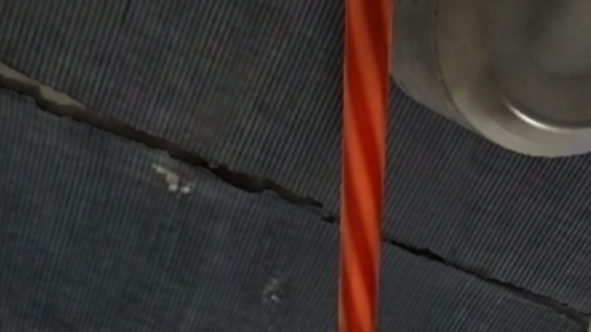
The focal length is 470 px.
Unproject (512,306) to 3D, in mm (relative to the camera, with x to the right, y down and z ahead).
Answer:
(123, 80, 254)

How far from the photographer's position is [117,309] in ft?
0.86

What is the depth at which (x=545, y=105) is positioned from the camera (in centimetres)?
10.9

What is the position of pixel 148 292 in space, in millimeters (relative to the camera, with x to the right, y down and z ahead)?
(-82, 72, 259)

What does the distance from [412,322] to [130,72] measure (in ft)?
0.66

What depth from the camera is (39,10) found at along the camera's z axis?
0.22m

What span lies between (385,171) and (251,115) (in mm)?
73

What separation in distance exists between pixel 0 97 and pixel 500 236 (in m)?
0.26

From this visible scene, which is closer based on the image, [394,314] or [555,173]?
[555,173]

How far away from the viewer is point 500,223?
242mm

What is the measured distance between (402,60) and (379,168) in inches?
3.05

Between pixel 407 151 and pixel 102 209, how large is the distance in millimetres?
161

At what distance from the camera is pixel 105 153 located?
0.24 m

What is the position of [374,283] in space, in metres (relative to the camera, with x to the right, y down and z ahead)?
(0.017, 0.026, 0.099)

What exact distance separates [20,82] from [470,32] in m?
0.22

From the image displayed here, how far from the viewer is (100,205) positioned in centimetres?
24.7

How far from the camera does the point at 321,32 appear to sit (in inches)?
8.75

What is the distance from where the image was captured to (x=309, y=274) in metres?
0.25

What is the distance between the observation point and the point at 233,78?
22.9 cm
